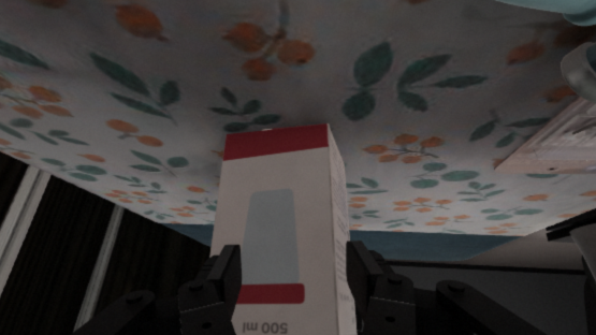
The estimated depth of the spot at pixel (174,294) from the camera is 100 cm.
The spot at pixel (354,207) has a depth from the camera of 46 cm.
The camera depth at the spot at pixel (506,100) is 22 cm.
Behind the spot at pixel (382,64), at a greater camera distance, sits the spot at pixel (580,233), by 27 cm.
The distance separating the spot at pixel (494,224) and the spot at pixel (174,294) is roughly 94 cm.
In this image, the depth of the spot at pixel (281,230) is roughly 22 cm.
The segment joining the spot at pixel (506,100) and the spot at pixel (281,230) has a length of 18 cm.
The distance from the camera to the spot at pixel (494,224) is 50 cm.
